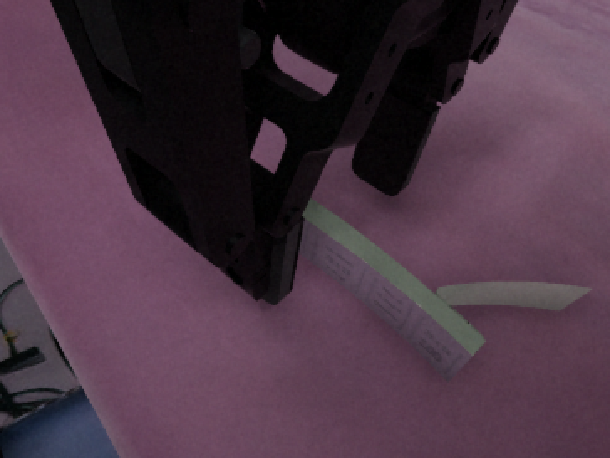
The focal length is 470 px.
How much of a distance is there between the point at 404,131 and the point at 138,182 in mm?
99

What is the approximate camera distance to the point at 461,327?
0.459 feet

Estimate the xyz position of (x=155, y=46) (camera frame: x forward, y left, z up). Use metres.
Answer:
(0.052, 0.017, 0.020)

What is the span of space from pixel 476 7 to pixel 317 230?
0.253 ft

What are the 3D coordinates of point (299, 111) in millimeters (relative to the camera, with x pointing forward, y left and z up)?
(93, 2, 23)

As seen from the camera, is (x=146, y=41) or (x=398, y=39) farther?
(x=398, y=39)

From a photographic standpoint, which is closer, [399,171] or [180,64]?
[180,64]

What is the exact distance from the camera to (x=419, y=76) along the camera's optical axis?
0.149 meters

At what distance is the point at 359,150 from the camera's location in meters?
0.177

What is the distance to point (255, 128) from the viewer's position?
112mm

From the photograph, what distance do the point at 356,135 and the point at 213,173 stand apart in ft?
0.116

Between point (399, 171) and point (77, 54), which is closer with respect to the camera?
point (77, 54)

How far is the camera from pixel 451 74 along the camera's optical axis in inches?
5.55

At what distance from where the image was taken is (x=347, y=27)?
85 mm

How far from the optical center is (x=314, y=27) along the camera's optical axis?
0.084 m

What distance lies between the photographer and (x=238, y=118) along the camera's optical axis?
0.071 meters

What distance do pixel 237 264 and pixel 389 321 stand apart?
0.061 metres
